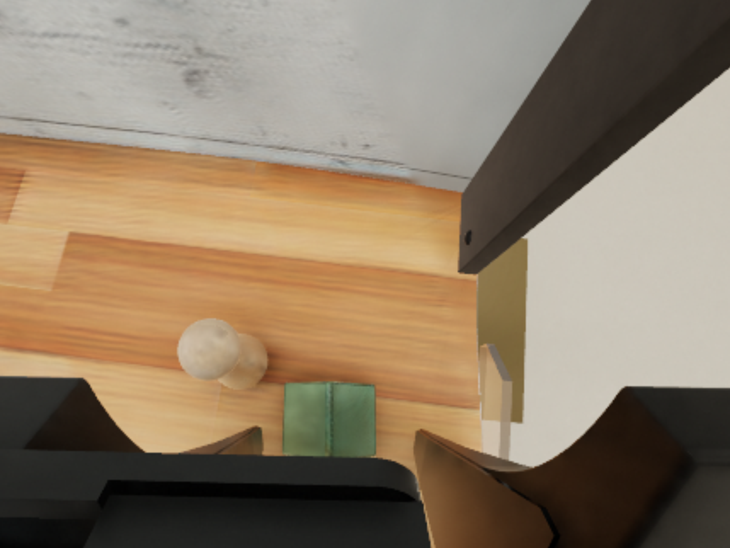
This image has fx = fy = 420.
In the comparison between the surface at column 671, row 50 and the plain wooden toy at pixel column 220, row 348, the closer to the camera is the surface at column 671, row 50.
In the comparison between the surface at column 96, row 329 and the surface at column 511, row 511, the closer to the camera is the surface at column 511, row 511.
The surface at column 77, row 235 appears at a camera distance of 19.1 cm.
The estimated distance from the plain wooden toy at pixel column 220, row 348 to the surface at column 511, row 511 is 8.8 cm.
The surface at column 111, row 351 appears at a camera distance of 17.7 cm.
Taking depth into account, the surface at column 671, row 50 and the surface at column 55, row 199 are 23.8 cm apart.
